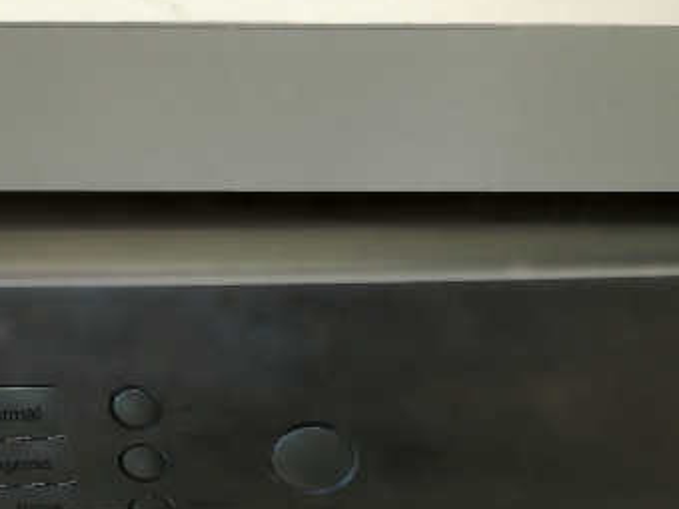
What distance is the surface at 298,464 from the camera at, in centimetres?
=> 16.5 centimetres or so.
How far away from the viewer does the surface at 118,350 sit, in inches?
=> Maybe 5.9 inches.
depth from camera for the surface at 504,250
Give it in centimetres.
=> About 15.4 centimetres from the camera.
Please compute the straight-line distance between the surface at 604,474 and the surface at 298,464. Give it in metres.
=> roughly 0.080 metres
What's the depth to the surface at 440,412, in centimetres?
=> The camera is 16.1 centimetres from the surface at 440,412.
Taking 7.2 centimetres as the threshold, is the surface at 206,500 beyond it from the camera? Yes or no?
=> yes
